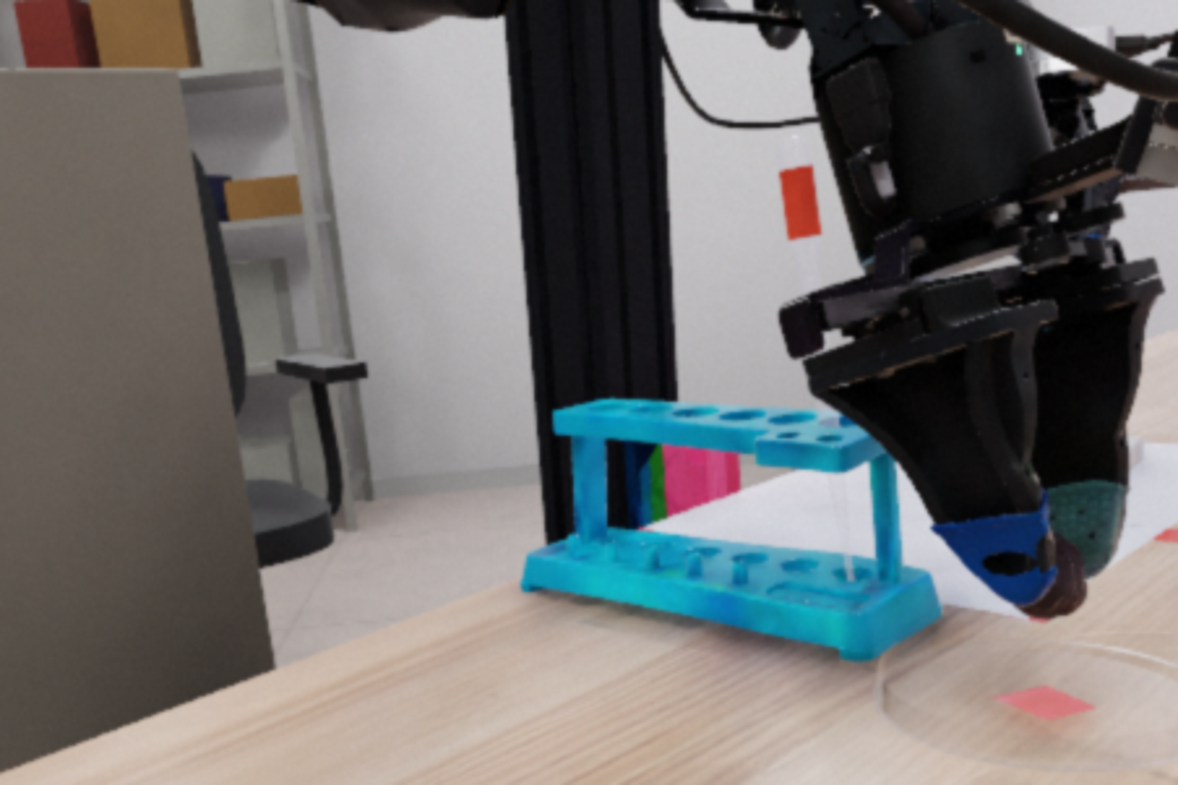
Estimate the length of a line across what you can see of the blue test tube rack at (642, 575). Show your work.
Physical size ≈ 8.4 cm
Edges: (725, 622), (768, 407)
Apparent size = sqrt((768 - 725)^2 + (622 - 407)^2) = 219 px
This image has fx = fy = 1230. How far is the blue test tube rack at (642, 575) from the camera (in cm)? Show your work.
Depth = focal length * physical size / apparent size = 1230 * 8.4 / 219 = 47.2 cm
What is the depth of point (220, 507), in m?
1.120
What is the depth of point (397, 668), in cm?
45.2
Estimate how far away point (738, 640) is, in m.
0.447
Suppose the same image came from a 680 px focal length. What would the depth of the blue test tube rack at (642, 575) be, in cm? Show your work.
Depth = focal length * physical size / apparent size = 680 * 8.4 / 219 = 26.1 cm
